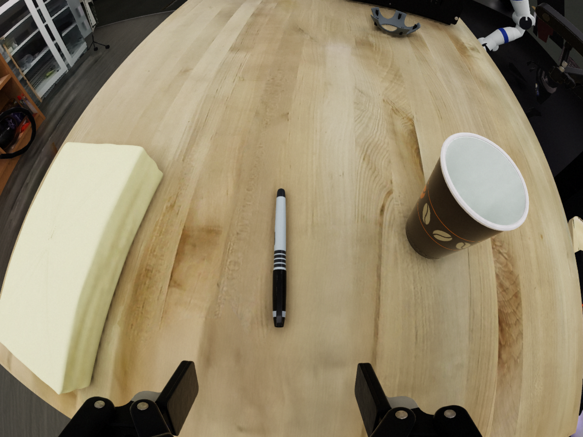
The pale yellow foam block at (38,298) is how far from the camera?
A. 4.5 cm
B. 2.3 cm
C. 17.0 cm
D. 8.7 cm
C. 17.0 cm
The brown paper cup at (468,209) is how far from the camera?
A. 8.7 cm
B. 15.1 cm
B. 15.1 cm
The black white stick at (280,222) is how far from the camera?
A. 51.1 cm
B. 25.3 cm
B. 25.3 cm
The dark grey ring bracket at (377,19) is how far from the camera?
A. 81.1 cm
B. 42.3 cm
B. 42.3 cm
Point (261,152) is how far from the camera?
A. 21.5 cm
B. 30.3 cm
B. 30.3 cm
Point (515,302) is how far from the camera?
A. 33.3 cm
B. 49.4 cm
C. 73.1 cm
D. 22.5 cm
D. 22.5 cm
